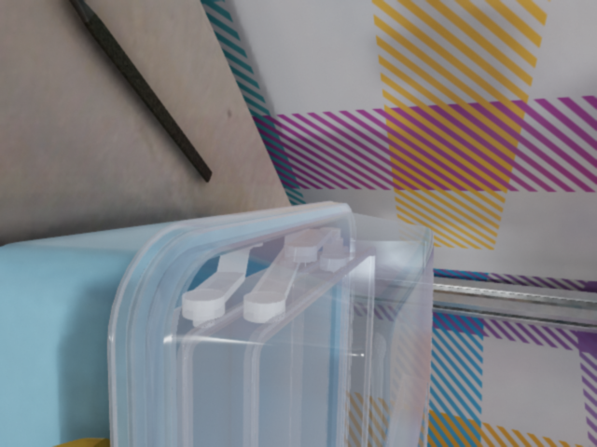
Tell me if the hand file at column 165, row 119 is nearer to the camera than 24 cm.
yes
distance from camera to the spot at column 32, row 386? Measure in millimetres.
I'd estimate 98 mm.
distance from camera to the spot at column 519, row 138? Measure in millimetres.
266 mm from the camera.
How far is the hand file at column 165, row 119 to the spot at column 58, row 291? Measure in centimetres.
Approximately 10.1 cm.
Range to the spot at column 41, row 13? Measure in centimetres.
12.4 cm, roughly.
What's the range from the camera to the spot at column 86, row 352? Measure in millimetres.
It's roughly 88 mm from the lens.
